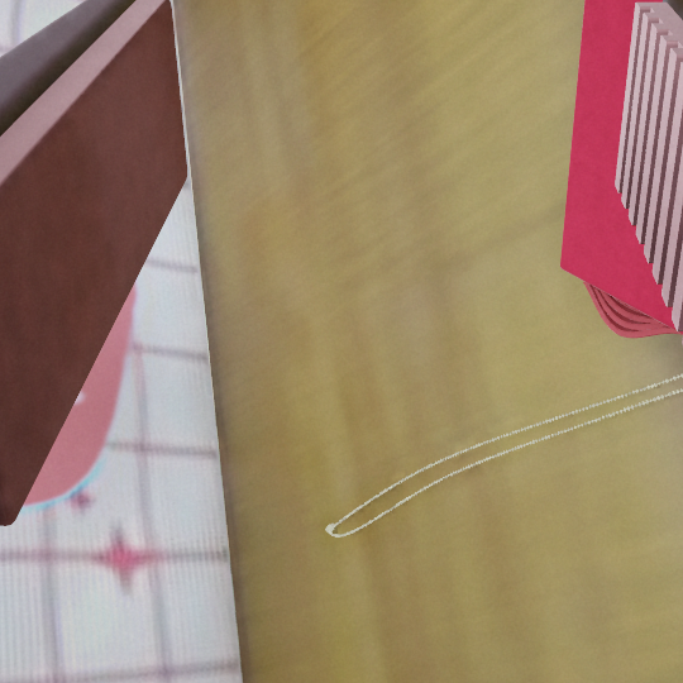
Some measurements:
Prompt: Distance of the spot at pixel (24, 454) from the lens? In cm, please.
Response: 6.7 cm.

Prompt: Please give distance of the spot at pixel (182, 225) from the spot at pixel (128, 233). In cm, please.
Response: 37.2 cm.

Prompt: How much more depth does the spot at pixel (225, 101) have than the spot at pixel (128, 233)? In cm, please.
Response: 36.0 cm.

